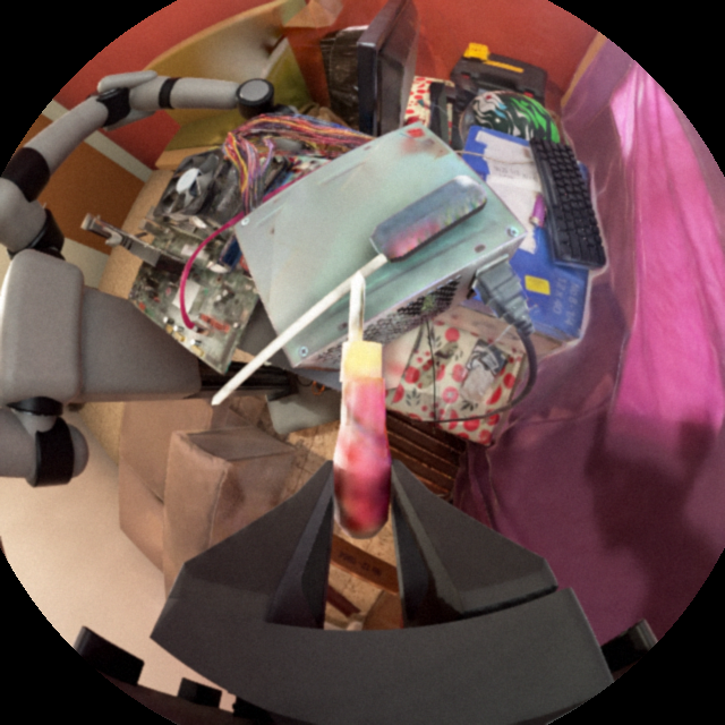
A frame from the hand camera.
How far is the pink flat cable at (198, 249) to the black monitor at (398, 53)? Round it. 38 centimeters
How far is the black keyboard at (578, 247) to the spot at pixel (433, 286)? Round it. 41 centimeters
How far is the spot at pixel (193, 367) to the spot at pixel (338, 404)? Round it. 78 centimeters
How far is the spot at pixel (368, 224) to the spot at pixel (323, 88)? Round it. 131 centimeters
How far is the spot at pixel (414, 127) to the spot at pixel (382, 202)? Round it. 7 centimeters
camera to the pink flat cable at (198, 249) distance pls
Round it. 20 centimeters
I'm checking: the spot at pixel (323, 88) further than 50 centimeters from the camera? yes
